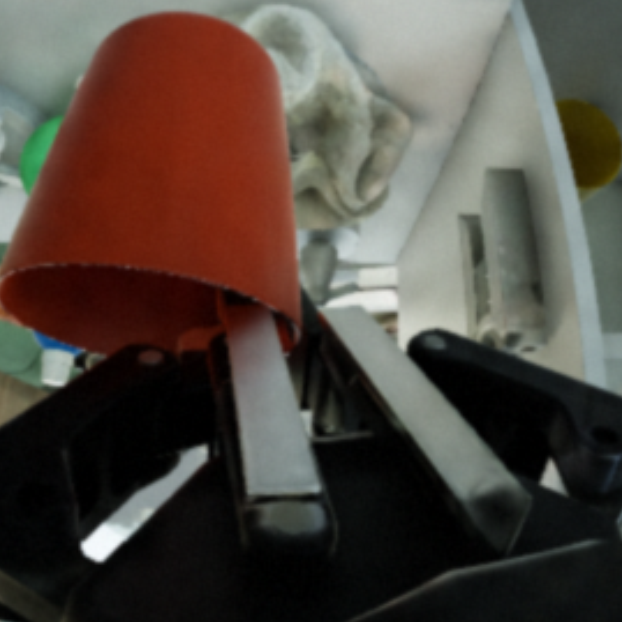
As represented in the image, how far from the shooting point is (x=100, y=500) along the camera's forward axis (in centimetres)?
10.5

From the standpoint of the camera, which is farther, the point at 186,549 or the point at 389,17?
the point at 389,17

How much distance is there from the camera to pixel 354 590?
7.3 cm

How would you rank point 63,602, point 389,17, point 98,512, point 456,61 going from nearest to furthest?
point 63,602
point 98,512
point 389,17
point 456,61

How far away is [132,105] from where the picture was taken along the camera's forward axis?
12.8 centimetres

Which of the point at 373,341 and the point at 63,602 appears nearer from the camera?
the point at 63,602

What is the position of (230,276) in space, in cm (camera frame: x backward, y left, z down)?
(-11.8, 1.6, -0.7)

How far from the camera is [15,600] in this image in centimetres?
7.6

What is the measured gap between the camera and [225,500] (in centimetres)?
8.7

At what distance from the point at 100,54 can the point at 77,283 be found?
0.067 metres

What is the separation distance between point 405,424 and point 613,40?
402 millimetres

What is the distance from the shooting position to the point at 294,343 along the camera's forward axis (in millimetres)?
151

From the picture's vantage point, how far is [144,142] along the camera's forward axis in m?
0.123

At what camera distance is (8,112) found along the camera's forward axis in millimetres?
296

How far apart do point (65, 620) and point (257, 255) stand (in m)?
0.080

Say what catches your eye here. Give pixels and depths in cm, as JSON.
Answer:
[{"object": "red cup", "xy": [209, 209], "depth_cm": 12.1}]

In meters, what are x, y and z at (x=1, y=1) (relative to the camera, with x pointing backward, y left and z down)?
(-0.231, 0.140, -0.143)

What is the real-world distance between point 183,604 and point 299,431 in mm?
30
